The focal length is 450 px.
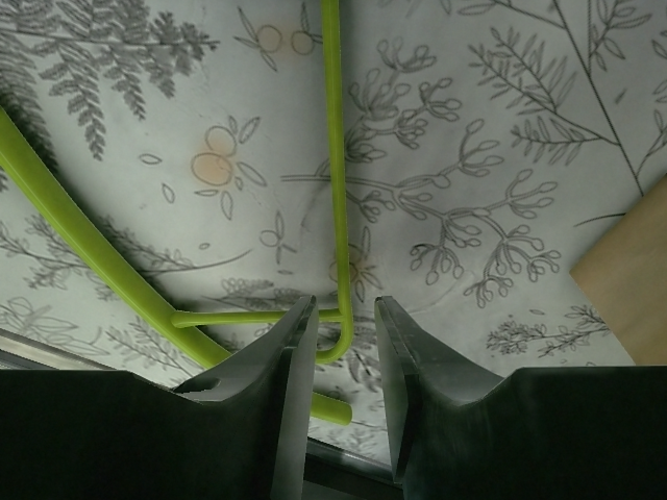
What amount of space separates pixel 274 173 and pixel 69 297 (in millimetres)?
98

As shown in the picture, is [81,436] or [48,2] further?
[48,2]

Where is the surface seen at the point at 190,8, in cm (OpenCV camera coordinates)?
(-3.8, -6.4, 11.9)

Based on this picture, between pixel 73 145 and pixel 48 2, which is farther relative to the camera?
pixel 73 145

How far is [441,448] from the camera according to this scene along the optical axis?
6.6cm

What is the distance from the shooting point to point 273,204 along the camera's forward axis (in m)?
0.149

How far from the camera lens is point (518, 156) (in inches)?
5.46

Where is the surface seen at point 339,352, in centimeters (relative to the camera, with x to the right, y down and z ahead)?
(0.2, 4.0, 17.4)

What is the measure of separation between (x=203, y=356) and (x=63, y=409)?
0.143m

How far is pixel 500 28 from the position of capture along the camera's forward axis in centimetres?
12.0

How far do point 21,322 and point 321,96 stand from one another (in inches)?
5.99

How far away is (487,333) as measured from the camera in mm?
178

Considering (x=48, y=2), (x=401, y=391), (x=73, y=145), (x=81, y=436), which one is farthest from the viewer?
(x=73, y=145)

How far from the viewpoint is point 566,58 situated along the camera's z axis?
0.123 meters

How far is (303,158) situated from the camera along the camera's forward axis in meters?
0.141

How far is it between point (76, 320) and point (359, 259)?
117mm

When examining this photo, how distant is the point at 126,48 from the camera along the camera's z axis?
124mm

